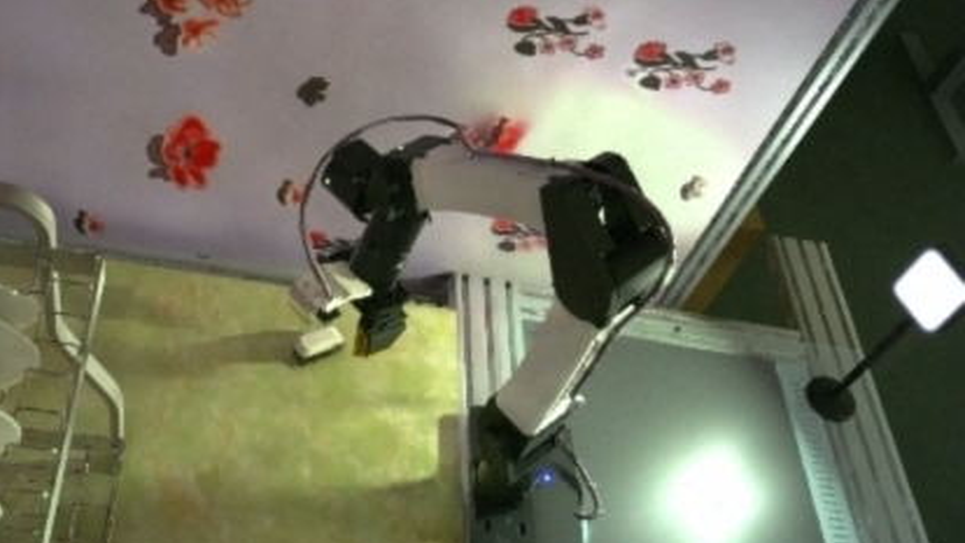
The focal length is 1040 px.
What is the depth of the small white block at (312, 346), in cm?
124.0
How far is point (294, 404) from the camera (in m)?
1.217
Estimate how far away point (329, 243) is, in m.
1.371
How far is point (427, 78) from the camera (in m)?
1.164
